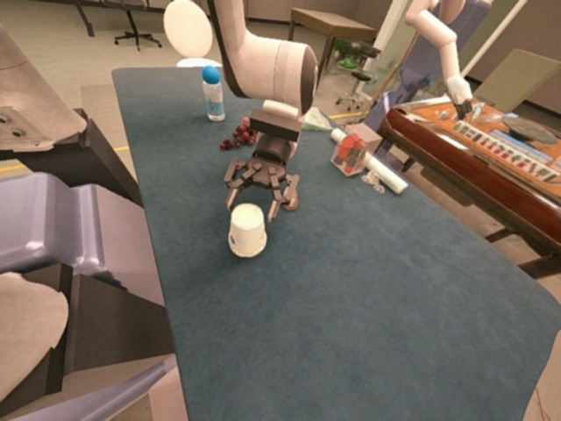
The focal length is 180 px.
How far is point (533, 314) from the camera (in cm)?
37.5
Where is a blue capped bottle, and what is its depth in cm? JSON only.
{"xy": [211, 98], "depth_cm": 55.8}
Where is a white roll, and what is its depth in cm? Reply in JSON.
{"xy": [390, 179], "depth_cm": 52.7}
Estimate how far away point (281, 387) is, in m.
0.252
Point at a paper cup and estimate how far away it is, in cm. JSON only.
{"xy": [248, 235], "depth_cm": 30.0}
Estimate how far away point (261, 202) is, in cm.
44.0
